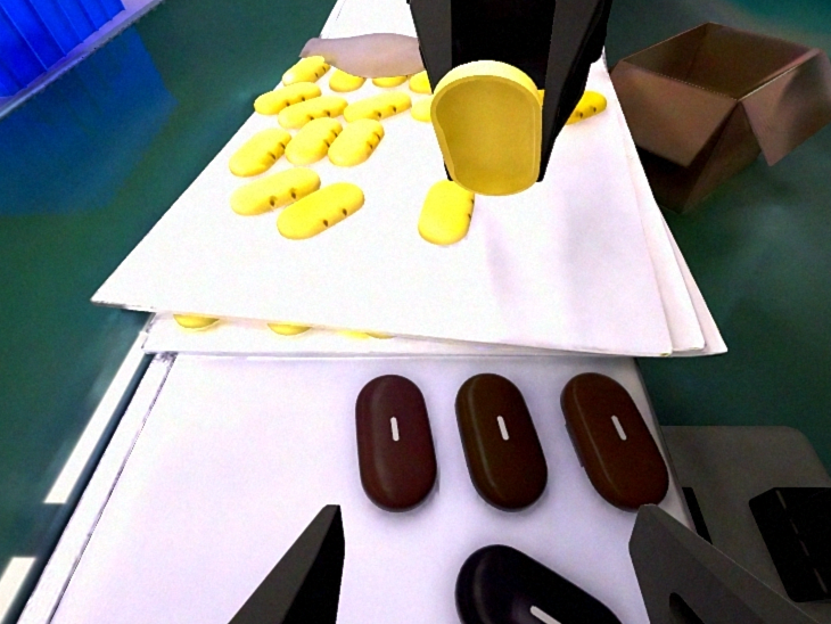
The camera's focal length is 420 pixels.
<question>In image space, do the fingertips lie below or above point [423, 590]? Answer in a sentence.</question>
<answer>In the picture, the fingertips are above point [423, 590].</answer>
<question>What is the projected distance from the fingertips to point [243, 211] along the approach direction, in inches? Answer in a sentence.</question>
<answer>The approach-axis offset between the TCP and point [243, 211] is 11.8 inches.</answer>
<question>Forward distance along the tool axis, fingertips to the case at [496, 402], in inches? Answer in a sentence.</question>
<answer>Along the gripper's pointing direction, the case at [496, 402] lies ahead of the fingertips by 5.8 inches.</answer>
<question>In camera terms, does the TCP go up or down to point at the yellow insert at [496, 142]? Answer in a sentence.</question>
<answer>In image space, the end effector points at the yellow insert at [496, 142] after moving up.</answer>
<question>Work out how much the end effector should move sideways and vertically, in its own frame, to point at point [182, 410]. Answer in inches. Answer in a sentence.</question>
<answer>To center point [182, 410] on the tool axis, the gripper moves 7.0 inches to the left and 3.8 inches down.</answer>
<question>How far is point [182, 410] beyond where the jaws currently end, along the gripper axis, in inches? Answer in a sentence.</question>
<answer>The approach depth from the fingertips to point [182, 410] is about 6.4 inches.</answer>
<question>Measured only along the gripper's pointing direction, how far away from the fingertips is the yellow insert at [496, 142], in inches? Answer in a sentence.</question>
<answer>The along-axis distance from the fingertips to the yellow insert at [496, 142] works out to 5.6 inches.</answer>
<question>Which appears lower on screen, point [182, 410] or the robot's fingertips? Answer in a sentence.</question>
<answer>The robot's fingertips are lower in the image.</answer>
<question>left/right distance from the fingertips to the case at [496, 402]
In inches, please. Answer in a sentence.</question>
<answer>Lining my fingers up with the case at [496, 402] takes a sideways move of 1.1 inches to the right.</answer>
